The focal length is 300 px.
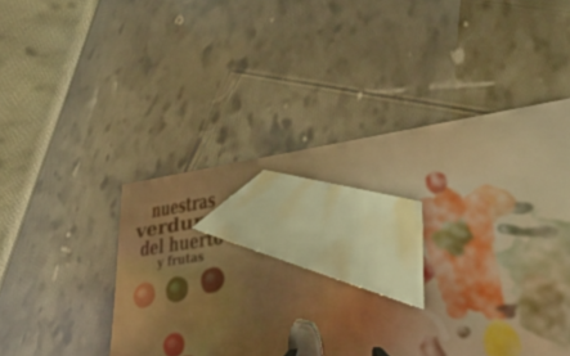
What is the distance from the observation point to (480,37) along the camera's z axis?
184mm

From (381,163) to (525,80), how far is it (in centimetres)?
9.6

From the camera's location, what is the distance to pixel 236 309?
0.17m

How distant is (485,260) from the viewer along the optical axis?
0.439ft

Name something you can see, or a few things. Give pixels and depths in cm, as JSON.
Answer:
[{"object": "flat pale slab", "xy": [363, 234], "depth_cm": 16.0}]

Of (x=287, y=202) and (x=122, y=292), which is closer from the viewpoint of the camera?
(x=287, y=202)

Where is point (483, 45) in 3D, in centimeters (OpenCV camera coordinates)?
(12.3, -8.0, 18.2)

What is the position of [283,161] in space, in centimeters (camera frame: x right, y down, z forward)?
(0.1, -0.8, 19.9)

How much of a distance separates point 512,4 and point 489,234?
0.484 ft

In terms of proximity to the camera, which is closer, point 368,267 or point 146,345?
point 368,267

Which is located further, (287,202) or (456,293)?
(287,202)

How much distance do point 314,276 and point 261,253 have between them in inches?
1.44

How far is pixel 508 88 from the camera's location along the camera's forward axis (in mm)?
166

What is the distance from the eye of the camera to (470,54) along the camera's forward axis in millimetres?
182

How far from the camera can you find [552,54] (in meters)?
0.16

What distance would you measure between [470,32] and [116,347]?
11.74 inches

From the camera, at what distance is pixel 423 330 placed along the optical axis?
5.19 inches

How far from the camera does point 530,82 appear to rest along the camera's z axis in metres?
0.16
